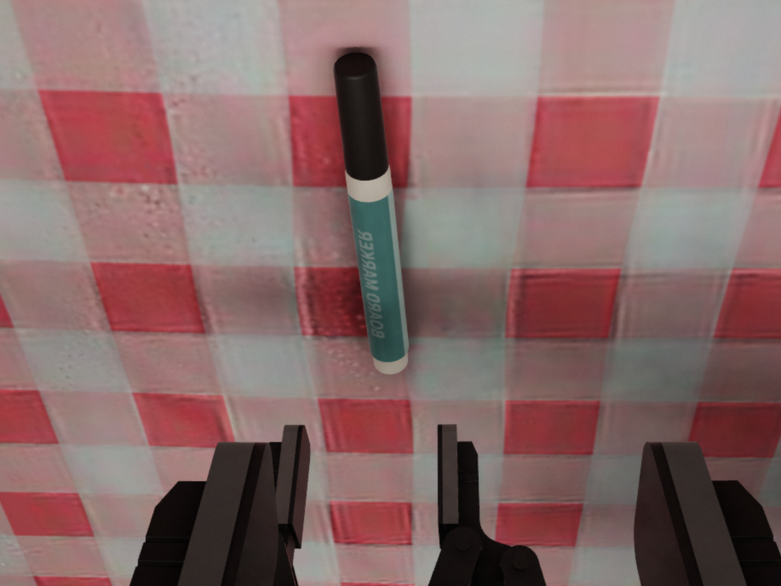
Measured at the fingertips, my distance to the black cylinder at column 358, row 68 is twenty-two centimetres.
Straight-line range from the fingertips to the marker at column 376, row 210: twenty-four centimetres.
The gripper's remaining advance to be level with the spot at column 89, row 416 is twenty-seven centimetres.
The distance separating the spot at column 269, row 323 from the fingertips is thirty centimetres.
